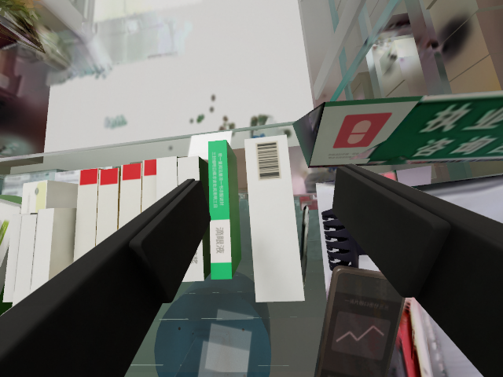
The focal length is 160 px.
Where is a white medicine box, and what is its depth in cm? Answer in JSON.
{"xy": [273, 240], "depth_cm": 12.2}
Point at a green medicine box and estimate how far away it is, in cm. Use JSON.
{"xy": [222, 166], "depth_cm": 17.1}
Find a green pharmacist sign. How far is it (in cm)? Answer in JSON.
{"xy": [470, 118], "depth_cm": 14.7}
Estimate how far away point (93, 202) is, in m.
0.18
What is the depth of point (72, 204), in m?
0.24
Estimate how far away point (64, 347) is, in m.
0.02
